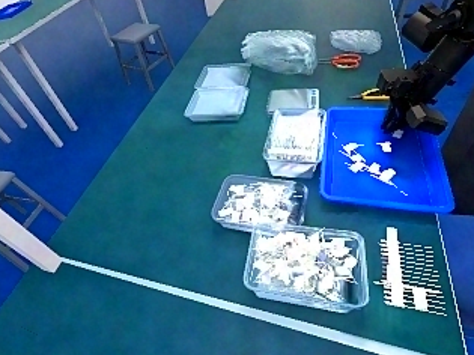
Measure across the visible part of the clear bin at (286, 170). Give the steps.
Real span ≈ 12.4 cm
Opposite edges: (266, 139), (323, 144)
Span in the image = √((323 - 266)² + (144 - 139)²) = 57 px
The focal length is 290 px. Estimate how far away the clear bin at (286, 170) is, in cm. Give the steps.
Distance = focal length · real span / span in the image = 290 · 12.4 / 57 = 63.1 cm
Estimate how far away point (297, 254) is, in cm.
43.9
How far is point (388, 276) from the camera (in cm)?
46.2
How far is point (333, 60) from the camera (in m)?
0.929
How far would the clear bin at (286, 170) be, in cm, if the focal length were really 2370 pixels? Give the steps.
Distance = focal length · real span / span in the image = 2370 · 12.4 / 57 = 515.6 cm
